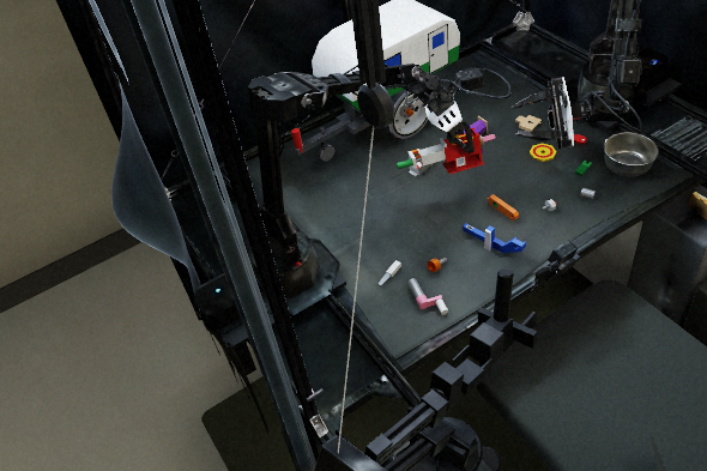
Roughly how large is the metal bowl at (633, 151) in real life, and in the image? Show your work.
Actual size ≈ 11.6 cm
Edge pixels: (605, 154), (658, 154)
Apparent size = 658 - 605 = 53 px
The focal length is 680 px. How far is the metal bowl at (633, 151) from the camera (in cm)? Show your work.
Distance = focal length * actual size / apparent size = 680 * 11.6 / 53 = 148.8 cm
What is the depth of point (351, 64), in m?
1.536
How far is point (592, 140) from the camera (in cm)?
166.2
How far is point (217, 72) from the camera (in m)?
0.695
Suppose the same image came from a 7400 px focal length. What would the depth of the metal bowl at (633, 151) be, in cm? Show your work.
Distance = focal length * actual size / apparent size = 7400 * 11.6 / 53 = 1619.6 cm
